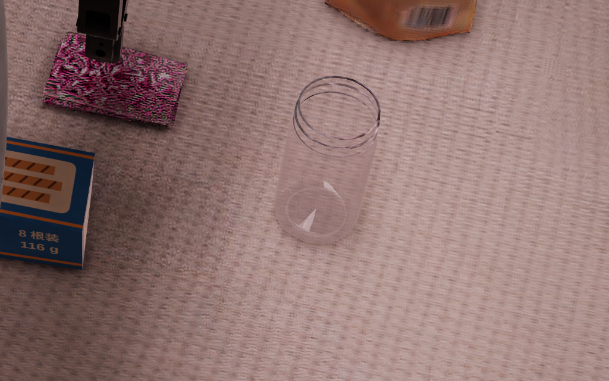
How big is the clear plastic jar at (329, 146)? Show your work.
True size ≈ 11.4 cm
Opposite edges: (311, 242), (344, 76)
Size in the image = √((344 - 311)² + (242 - 76)²) = 169 px
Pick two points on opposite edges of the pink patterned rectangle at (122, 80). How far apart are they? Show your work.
True size ≈ 8.7 cm
Opposite edges: (54, 62), (177, 96)
Size in the image = √((177 - 54)² + (96 - 62)²) = 128 px
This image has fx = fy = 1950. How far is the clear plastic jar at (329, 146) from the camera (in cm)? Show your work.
Distance = focal length · true size / size in the image = 1950 · 11.4 / 169 = 131.5 cm
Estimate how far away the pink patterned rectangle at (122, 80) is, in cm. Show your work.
Distance = focal length · true size / size in the image = 1950 · 8.7 / 128 = 132.5 cm
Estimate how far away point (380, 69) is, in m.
1.370
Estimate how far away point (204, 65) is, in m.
1.351
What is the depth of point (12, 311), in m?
1.205
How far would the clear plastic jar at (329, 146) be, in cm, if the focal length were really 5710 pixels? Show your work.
Distance = focal length · true size / size in the image = 5710 · 11.4 / 169 = 385.2 cm
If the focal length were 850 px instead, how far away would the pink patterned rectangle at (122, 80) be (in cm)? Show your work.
Distance = focal length · true size / size in the image = 850 · 8.7 / 128 = 57.8 cm
